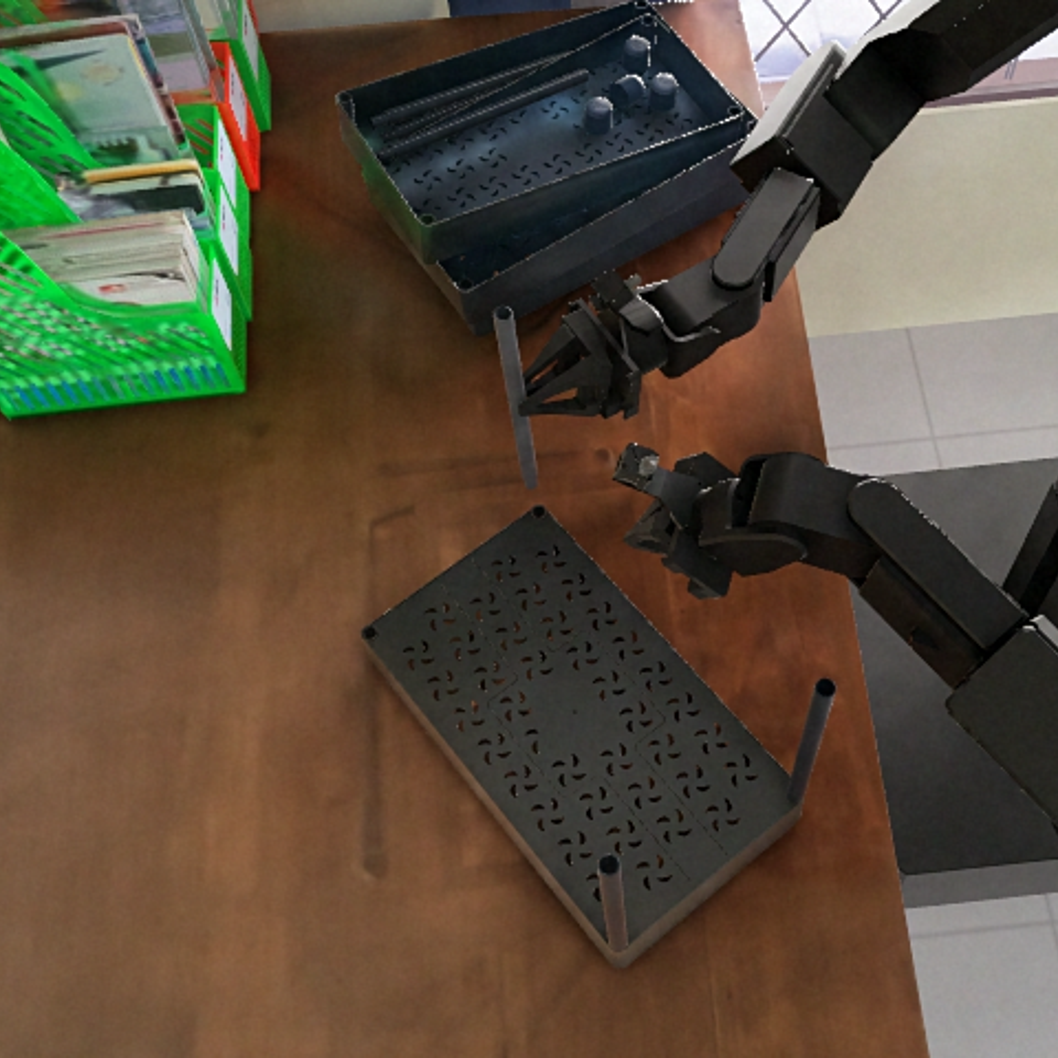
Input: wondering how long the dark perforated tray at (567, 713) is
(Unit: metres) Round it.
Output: 0.4 m
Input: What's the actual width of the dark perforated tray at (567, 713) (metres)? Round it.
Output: 0.2 m
